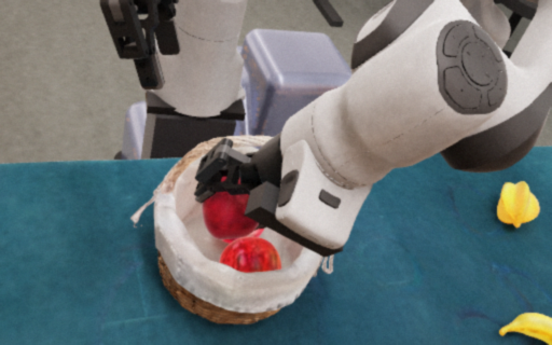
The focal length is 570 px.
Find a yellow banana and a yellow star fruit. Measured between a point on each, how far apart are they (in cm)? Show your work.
Yellow banana: at (532, 322), depth ≈ 79.0 cm
Yellow star fruit: at (509, 207), depth ≈ 95.3 cm
Gap across the image ≈ 15.5 cm
Depth gap = 95.3 − 79.0 = 16.3 cm
Total distance = √(gap across the image² + depth gap²) = √(15.5² + 16.3²) = 22.5 cm
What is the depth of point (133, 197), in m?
0.810
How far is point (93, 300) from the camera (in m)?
0.676
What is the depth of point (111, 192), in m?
0.807
